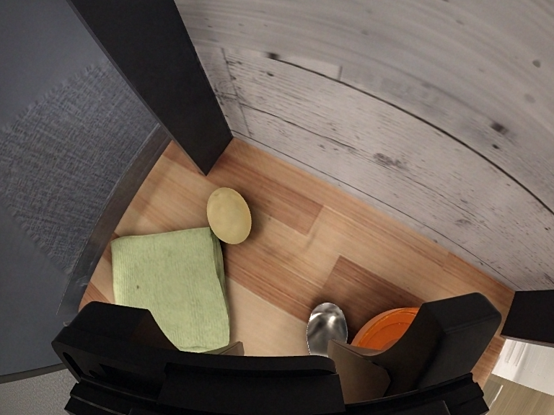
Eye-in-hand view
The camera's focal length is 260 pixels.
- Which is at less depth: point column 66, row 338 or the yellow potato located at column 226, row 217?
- Point column 66, row 338.
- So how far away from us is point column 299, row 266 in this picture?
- Approximately 19.9 cm.
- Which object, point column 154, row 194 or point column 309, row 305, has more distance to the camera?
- Point column 154, row 194.
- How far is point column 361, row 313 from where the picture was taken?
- Somewhere near 18.4 cm.
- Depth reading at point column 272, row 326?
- Point column 272, row 326 sits about 18.8 cm away.
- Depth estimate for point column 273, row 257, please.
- Roughly 20.3 cm from the viewpoint.
